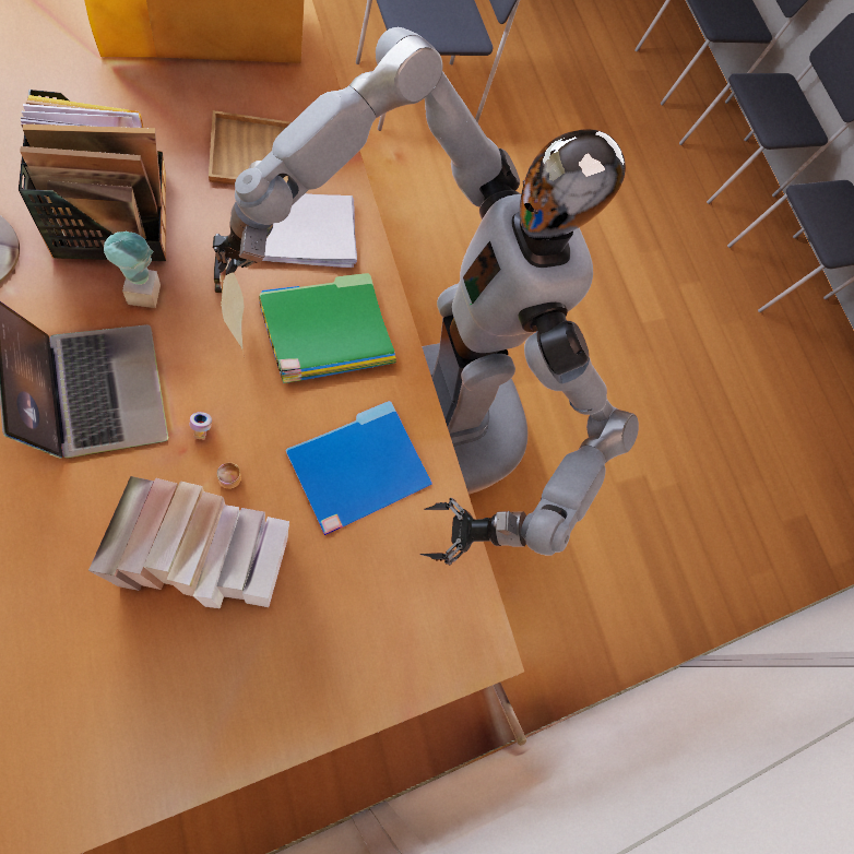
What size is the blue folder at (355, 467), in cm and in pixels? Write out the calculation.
Real size ≈ 29.5 cm
Endpoints: (305, 492), (411, 441)
Apparent size = √((411 - 305)² + (492 - 441)²) = 118 px
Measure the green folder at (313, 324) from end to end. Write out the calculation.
Real size ≈ 30.1 cm
Endpoints: (269, 334), (380, 311)
Apparent size = √((380 - 269)² + (334 - 311)²) = 113 px
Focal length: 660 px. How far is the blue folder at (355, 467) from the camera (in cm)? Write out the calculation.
Depth = focal length · real size / apparent size = 660 · 29.5 / 118 = 165.0 cm
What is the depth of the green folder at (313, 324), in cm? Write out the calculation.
Depth = focal length · real size / apparent size = 660 · 30.1 / 113 = 175.8 cm
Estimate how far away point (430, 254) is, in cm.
289.7
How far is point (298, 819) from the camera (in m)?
2.013
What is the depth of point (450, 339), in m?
1.766
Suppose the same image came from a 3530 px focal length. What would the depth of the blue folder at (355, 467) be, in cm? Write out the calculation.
Depth = focal length · real size / apparent size = 3530 · 29.5 / 118 = 882.5 cm
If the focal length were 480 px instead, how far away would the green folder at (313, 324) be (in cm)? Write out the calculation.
Depth = focal length · real size / apparent size = 480 · 30.1 / 113 = 127.9 cm
